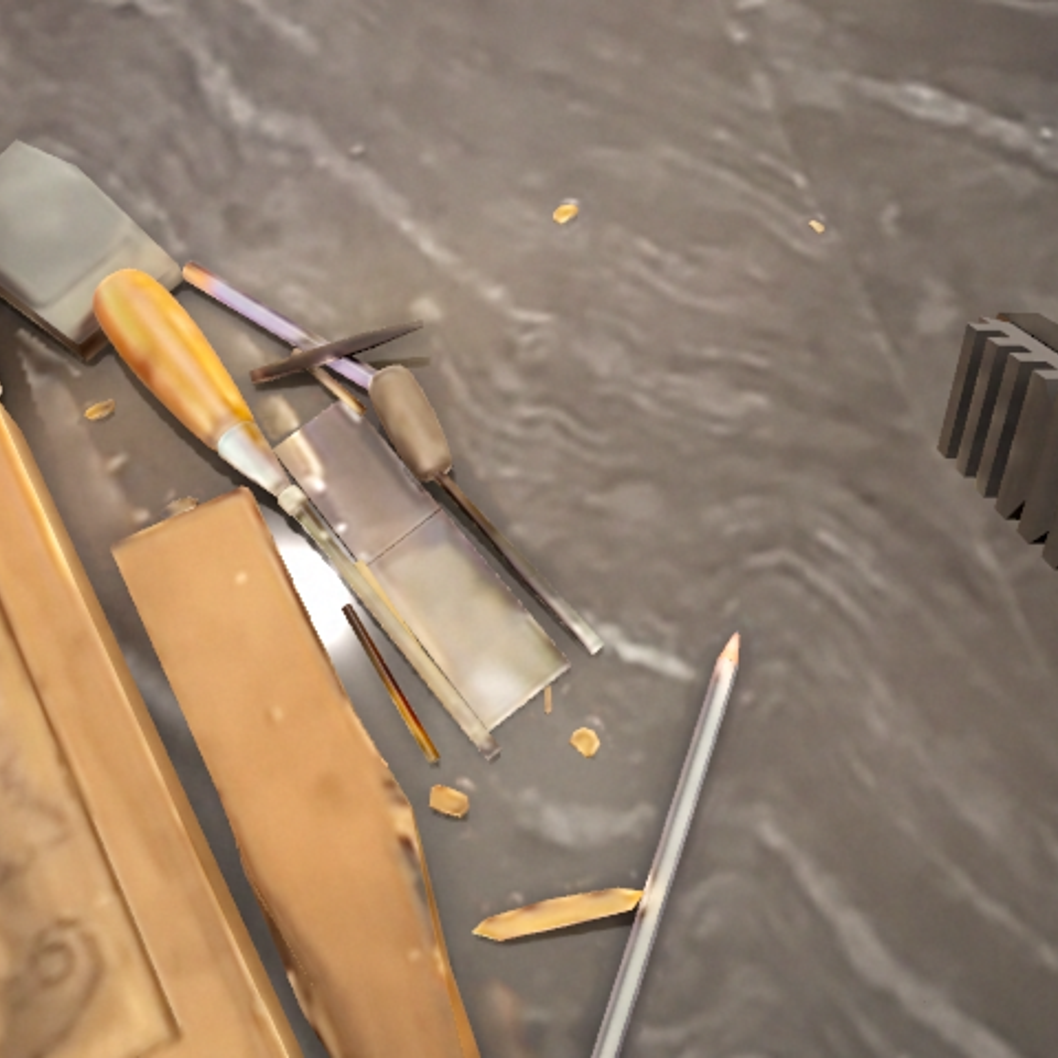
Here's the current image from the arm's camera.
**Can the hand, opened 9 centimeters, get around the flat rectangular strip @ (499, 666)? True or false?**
True

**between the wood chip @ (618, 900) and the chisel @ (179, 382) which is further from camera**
The chisel

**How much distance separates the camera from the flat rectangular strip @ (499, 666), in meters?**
Approximately 0.392 meters

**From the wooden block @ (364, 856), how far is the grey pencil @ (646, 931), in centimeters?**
Approximately 9.7 centimeters

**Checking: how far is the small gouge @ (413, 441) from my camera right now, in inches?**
Approximately 16.2 inches

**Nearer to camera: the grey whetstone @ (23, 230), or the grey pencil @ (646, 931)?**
The grey pencil

